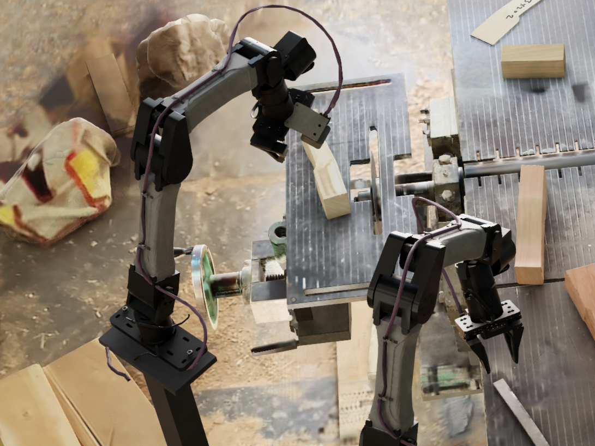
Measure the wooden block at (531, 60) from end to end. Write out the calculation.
Real size ≈ 13.0 cm
Opposite edges: (500, 61), (566, 60)
Apparent size = √((566 - 500)² + (61 - 60)²) = 66 px
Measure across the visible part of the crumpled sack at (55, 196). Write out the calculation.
Real size ≈ 36.6 cm
Opposite edges: (20, 240), (107, 133)
Apparent size = √((107 - 20)² + (240 - 133)²) = 138 px
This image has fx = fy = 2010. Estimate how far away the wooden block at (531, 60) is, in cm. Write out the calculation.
Depth = focal length · real size / apparent size = 2010 · 13.0 / 66 = 395.9 cm
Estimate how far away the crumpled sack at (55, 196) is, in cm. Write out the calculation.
Depth = focal length · real size / apparent size = 2010 · 36.6 / 138 = 533.1 cm
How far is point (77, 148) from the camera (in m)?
5.17
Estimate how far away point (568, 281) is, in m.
3.59
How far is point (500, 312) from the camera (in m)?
3.38
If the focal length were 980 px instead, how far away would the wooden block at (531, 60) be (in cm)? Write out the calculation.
Depth = focal length · real size / apparent size = 980 · 13.0 / 66 = 193.0 cm
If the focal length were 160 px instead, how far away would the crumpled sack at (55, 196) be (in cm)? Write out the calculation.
Depth = focal length · real size / apparent size = 160 · 36.6 / 138 = 42.4 cm
